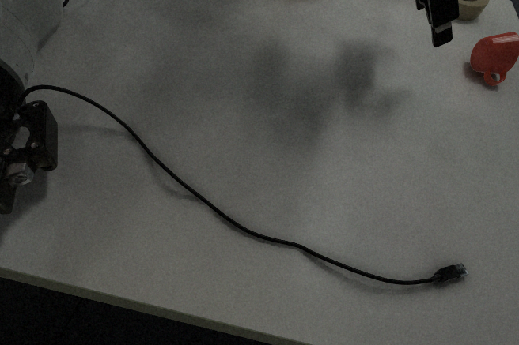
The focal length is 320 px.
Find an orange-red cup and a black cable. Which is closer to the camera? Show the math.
Orange-red cup: pixel (506, 51), depth ~ 46.9 cm
Black cable: pixel (452, 270), depth ~ 31.2 cm
Compare the depths: 31.2 < 46.9
Answer: black cable
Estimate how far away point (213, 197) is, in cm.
32.5
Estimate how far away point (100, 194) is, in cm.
30.9
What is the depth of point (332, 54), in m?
0.477
